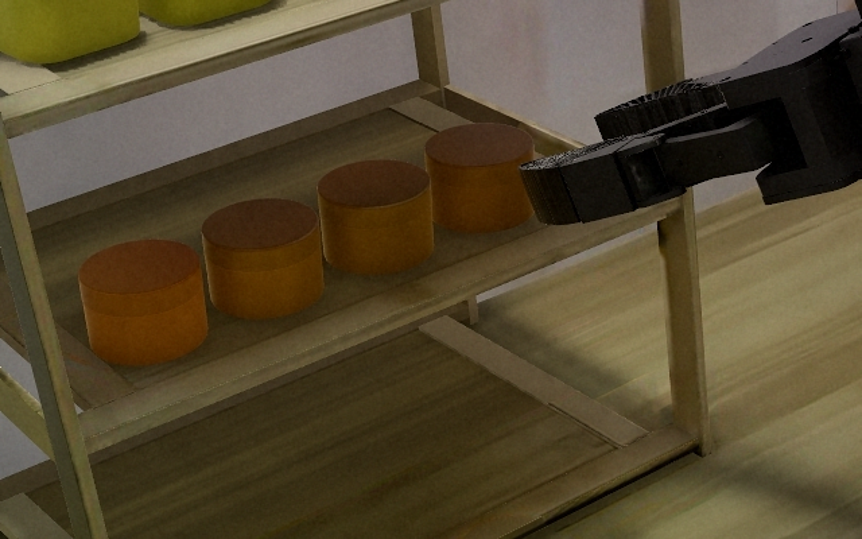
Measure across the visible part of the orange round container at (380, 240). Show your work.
Physical size ≈ 5.1 cm
Edges: (323, 246), (433, 235)
Size in pixels = sqrt((433 - 323)^2 + (246 - 235)^2) = 111 px
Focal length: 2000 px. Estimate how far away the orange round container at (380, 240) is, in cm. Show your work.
Depth = focal length * physical size / size in pixels = 2000 * 5.1 / 111 = 91.9 cm
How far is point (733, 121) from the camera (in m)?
0.823
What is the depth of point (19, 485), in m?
1.016
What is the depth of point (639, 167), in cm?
82.4
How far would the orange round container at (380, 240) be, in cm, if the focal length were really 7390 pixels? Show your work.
Depth = focal length * physical size / size in pixels = 7390 * 5.1 / 111 = 339.5 cm
